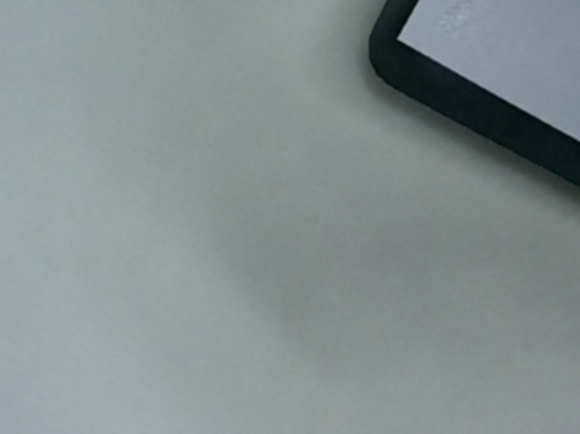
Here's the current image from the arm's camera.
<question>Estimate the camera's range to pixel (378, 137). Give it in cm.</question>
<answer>22.8 cm</answer>
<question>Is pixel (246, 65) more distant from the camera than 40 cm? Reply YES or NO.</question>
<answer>NO</answer>
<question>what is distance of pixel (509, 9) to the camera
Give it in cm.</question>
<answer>21.7 cm</answer>
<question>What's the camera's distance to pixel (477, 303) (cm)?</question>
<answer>23.0 cm</answer>
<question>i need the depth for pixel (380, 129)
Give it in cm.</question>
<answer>22.8 cm</answer>
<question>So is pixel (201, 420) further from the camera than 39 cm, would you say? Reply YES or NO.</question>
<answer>NO</answer>
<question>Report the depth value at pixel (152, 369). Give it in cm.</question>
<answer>23.5 cm</answer>
